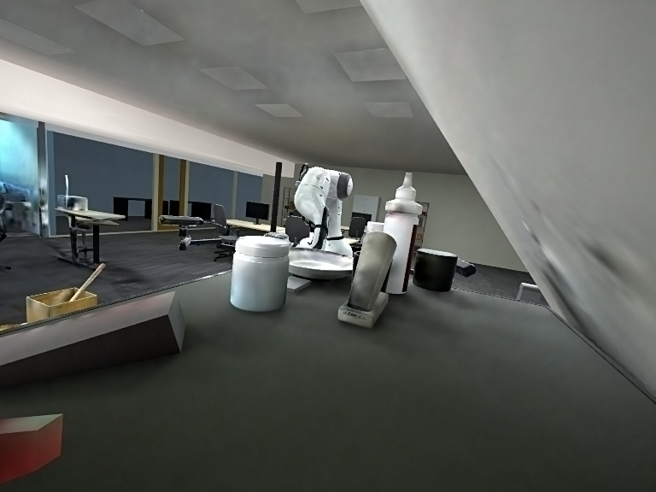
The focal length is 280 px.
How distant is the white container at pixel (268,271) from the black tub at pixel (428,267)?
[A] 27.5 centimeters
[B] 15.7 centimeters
[A] 27.5 centimeters

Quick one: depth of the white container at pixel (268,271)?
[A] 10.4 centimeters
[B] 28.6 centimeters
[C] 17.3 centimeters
[B] 28.6 centimeters

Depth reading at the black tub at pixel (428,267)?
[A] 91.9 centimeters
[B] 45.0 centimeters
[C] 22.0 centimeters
[B] 45.0 centimeters

